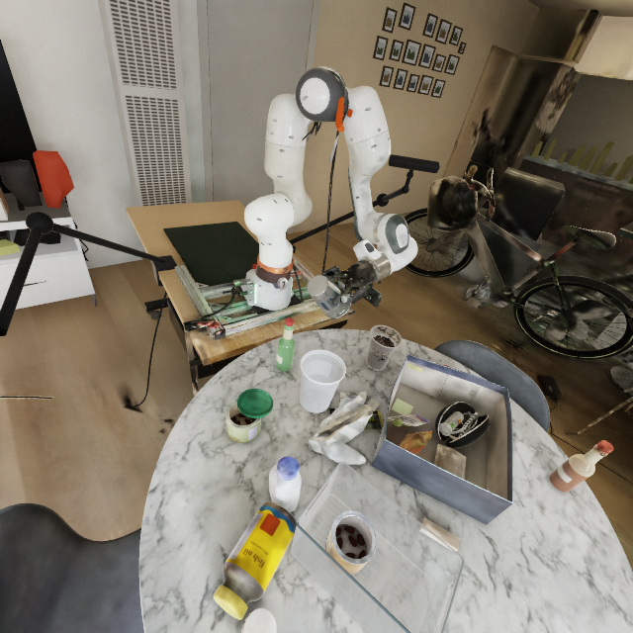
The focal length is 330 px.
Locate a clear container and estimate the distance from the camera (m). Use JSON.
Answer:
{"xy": [417, 574], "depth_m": 0.617}

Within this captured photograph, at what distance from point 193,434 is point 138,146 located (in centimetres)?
210.1

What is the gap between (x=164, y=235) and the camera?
151.2 cm

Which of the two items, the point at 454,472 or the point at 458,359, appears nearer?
the point at 454,472

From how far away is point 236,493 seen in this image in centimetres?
68.2

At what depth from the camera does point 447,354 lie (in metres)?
1.191

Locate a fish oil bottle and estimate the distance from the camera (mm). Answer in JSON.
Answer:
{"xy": [260, 543], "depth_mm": 550}

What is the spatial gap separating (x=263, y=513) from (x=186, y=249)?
1.156m

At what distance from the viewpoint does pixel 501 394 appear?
2.859ft

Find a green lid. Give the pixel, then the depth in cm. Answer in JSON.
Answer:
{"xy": [259, 401], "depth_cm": 79.0}

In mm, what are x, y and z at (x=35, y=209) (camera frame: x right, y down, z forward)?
(-1536, -586, 1785)

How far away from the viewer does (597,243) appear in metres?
1.873

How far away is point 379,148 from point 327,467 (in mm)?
783

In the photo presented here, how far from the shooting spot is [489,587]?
62.2 cm

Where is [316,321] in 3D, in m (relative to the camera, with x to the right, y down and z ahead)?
(-0.002, 0.020, 1.217)

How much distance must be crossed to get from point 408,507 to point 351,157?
2.815ft

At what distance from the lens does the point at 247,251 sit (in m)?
1.501

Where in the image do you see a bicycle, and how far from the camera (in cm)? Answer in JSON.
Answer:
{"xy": [444, 197], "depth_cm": 221.7}

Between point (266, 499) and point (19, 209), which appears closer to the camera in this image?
point (266, 499)

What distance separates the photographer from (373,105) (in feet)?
2.555

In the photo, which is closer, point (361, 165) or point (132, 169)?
point (361, 165)
